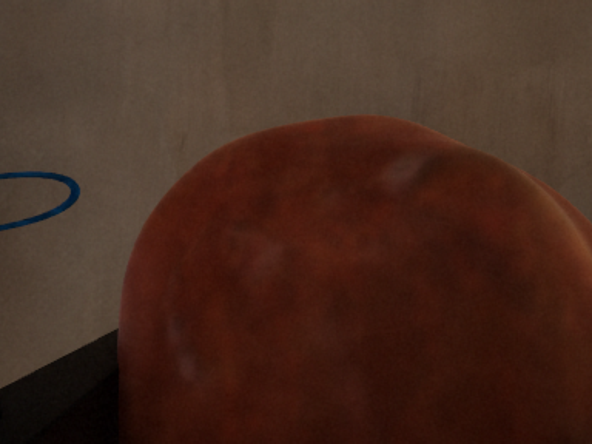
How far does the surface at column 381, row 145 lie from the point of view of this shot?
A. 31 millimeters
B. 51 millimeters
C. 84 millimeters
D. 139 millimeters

C. 84 millimeters

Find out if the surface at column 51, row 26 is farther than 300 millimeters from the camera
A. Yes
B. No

B. No

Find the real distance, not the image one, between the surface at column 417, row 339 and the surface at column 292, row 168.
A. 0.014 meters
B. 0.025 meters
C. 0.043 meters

B. 0.025 meters

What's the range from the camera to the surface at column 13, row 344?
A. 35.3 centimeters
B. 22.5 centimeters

B. 22.5 centimeters

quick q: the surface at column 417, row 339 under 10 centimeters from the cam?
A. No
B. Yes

B. Yes

